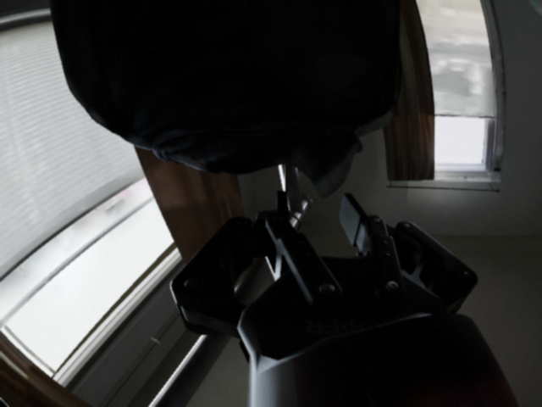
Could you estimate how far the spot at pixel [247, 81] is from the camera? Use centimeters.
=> 18.2 centimeters
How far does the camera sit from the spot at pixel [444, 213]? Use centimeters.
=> 154.1 centimeters
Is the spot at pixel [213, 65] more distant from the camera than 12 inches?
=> no
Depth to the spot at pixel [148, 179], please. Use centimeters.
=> 91.9 centimeters
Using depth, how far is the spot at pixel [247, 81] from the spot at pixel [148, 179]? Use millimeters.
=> 896 millimeters
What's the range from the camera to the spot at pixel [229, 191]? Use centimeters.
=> 147.0 centimeters
